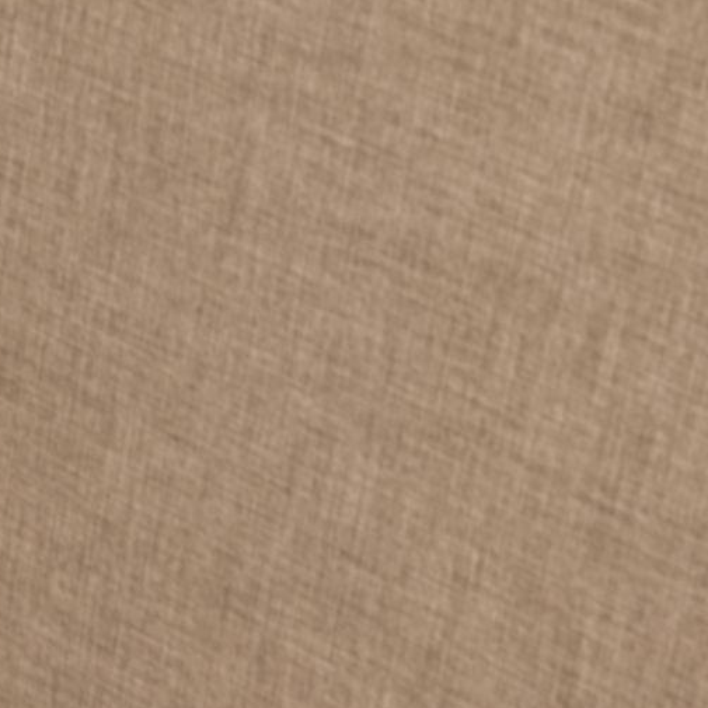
**Question:** How far is point (x=91, y=494) from me, looking through this camera, in centimetres?
**Answer:** 88.9

**Question:** What's the camera depth reading for point (x=604, y=14), in centimetres?
**Answer:** 76.0

**Question:** depth of point (x=502, y=623)
Answer in centimetres.
**Answer:** 81.9

**Question:** Need depth of point (x=609, y=44) from the camera. Answer in centimetres.
**Answer:** 76.2

**Question:** How far off is point (x=661, y=363) from whoever took this picture, in centimetres?
**Answer:** 77.4

**Question:** Depth of point (x=683, y=597) from the viewer, in centimetres?
**Answer:** 78.6

**Question:** quick q: point (x=355, y=27) under 33 centimetres from the cam? (Y/N)
**Answer:** N

